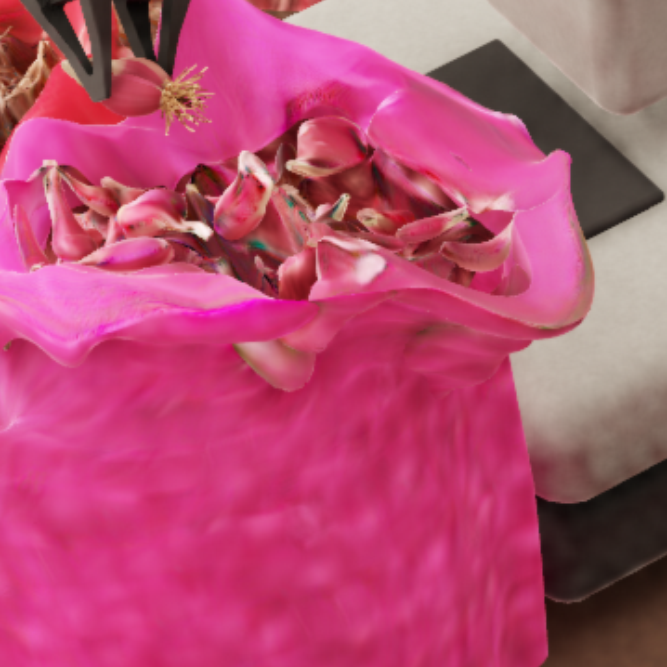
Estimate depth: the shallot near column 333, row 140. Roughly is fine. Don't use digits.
Two hundred ninety centimetres.
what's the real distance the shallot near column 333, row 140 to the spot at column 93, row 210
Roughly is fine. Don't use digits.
Sixteen centimetres.
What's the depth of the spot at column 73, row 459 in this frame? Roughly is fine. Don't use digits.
Two hundred seventy-six centimetres.
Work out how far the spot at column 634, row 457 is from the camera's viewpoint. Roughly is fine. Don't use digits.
Three hundred eight centimetres.
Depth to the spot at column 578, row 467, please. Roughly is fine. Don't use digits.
Three hundred six centimetres.
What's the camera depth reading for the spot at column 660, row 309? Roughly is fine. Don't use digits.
Three hundred ten centimetres.
